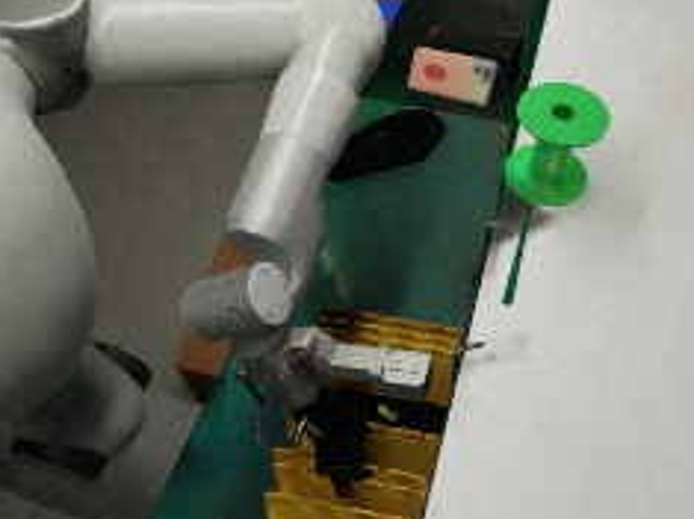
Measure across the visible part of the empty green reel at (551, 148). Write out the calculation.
Actual size ≈ 9.3 cm
Opposite edges: (534, 203), (573, 85)
Size in pixels = √((573 - 534)² + (203 - 85)²) = 124 px
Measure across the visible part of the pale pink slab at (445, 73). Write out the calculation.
Actual size ≈ 17.4 cm
Opposite edges: (410, 66), (493, 84)
Size in pixels = √((493 - 410)² + (84 - 66)²) = 85 px
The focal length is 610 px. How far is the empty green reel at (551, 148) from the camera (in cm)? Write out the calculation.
Distance from the camera = focal length × actual size / size in pixels = 610 × 9.3 / 124 = 45.8 cm
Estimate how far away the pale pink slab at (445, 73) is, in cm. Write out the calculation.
Distance from the camera = focal length × actual size / size in pixels = 610 × 17.4 / 85 = 124.9 cm
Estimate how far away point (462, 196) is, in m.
1.105
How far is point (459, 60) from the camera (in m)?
1.229
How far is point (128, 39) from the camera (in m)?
0.567
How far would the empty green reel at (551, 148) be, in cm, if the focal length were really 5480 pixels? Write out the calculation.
Distance from the camera = focal length × actual size / size in pixels = 5480 × 9.3 / 124 = 411.0 cm
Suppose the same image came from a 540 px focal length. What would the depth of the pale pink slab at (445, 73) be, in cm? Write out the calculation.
Distance from the camera = focal length × actual size / size in pixels = 540 × 17.4 / 85 = 110.5 cm
